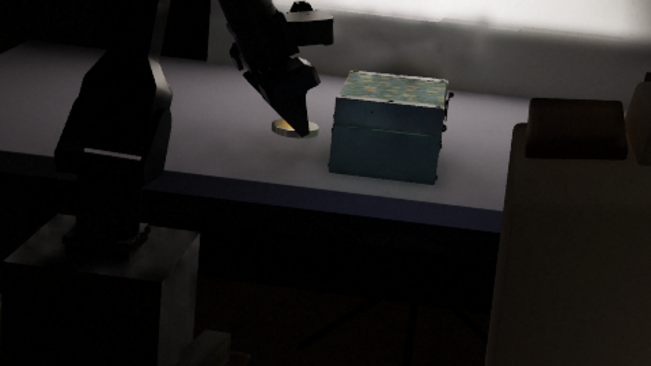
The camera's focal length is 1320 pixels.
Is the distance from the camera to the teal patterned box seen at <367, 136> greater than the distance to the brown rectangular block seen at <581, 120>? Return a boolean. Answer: true
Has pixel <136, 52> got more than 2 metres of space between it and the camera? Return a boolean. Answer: false
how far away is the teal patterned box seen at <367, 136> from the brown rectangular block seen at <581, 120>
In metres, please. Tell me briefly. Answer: Approximately 0.65 metres.
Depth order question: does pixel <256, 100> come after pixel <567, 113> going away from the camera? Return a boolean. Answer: true
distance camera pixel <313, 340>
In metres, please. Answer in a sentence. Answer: It's roughly 2.84 metres from the lens.
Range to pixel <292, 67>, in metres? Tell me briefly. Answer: 1.46 metres.
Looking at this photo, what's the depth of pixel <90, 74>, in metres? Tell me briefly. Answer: Roughly 1.18 metres from the viewpoint.
